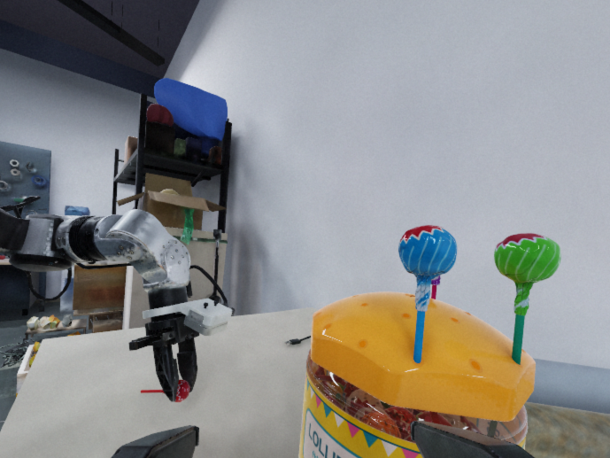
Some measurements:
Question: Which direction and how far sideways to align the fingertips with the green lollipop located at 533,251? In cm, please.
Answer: right by 12.4

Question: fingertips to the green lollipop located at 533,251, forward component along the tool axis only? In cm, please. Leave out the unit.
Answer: 5.4

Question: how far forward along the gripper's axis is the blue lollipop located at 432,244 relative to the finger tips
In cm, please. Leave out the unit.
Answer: 4.7

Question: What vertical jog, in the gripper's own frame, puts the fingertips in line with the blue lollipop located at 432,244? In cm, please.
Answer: up by 6.2

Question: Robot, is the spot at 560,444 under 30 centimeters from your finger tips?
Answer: No.

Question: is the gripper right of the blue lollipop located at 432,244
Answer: No.

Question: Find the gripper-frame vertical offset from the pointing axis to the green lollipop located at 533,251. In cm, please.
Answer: up by 5.9

